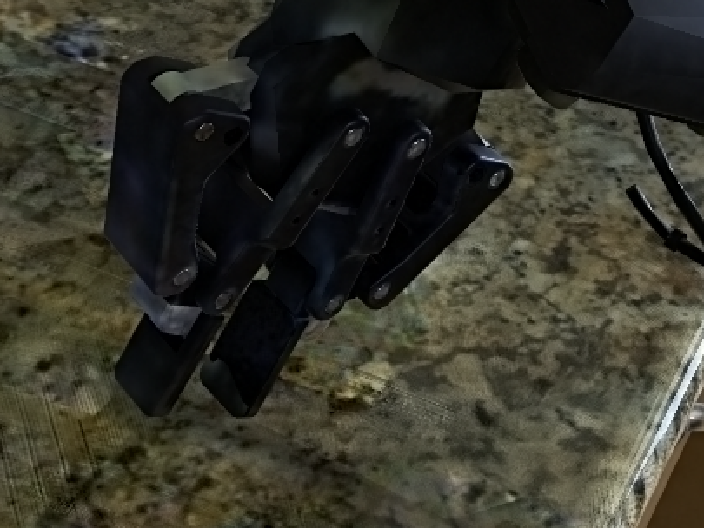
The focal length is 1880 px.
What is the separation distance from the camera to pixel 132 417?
2.370 feet

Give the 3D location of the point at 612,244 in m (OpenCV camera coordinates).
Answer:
(0.112, -0.009, 0.809)

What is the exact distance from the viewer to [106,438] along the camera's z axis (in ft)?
2.34

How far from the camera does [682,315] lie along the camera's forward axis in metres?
0.78

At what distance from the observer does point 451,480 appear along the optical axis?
708 millimetres

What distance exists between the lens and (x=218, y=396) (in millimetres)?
555

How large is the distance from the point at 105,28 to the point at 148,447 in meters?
0.27

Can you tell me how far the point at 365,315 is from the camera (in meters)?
0.77

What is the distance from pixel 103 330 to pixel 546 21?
39.4 centimetres

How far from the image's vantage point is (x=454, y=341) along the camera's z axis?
29.97 inches

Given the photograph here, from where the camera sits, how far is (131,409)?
0.72 meters

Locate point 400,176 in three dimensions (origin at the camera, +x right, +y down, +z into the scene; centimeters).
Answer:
(1.3, -2.4, 51.2)

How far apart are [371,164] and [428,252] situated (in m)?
0.05

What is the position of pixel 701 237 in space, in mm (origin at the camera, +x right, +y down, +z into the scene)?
(102, -8, 548)

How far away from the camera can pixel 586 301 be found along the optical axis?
782 mm
